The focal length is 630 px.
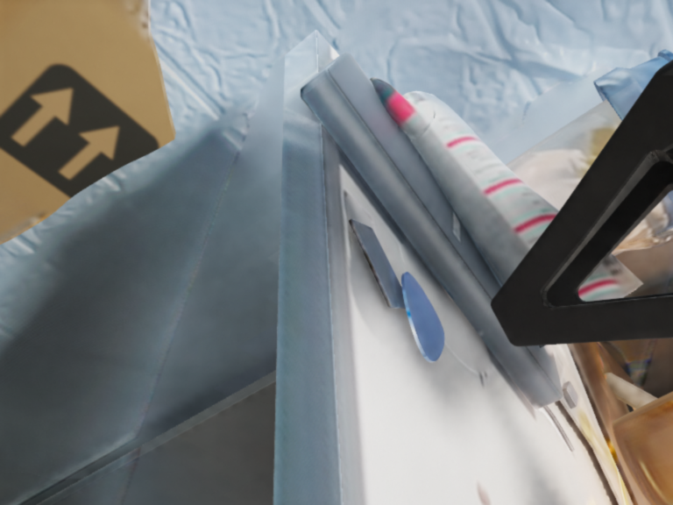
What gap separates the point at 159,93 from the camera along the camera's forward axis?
0.247 m

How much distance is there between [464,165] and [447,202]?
0.054 ft

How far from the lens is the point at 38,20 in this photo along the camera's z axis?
225 mm

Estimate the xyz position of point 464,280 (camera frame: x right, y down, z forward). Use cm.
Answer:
(4.8, 1.0, 23.5)

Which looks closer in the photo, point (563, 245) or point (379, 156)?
point (563, 245)

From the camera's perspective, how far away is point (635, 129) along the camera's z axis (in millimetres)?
149

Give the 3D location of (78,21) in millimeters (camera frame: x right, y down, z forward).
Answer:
(-93, -83, 227)

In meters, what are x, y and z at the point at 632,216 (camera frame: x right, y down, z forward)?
(0.095, -0.011, 0.203)

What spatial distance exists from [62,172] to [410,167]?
0.147 metres

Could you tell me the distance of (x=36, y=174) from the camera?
0.266 metres

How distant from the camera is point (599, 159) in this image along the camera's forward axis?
0.514 ft

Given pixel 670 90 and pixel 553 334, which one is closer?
pixel 670 90

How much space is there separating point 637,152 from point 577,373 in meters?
0.213

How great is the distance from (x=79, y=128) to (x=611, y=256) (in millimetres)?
216

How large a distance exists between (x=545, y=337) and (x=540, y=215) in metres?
0.086

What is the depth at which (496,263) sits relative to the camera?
255 mm

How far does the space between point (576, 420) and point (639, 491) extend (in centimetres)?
6.7

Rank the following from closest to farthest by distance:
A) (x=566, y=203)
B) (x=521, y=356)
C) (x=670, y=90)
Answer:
(x=670, y=90) < (x=566, y=203) < (x=521, y=356)

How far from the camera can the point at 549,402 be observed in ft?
0.827

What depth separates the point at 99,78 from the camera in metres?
0.241

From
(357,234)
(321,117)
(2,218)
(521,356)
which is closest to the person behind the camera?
(357,234)

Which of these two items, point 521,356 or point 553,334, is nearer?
point 553,334

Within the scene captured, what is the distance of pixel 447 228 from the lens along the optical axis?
0.775ft
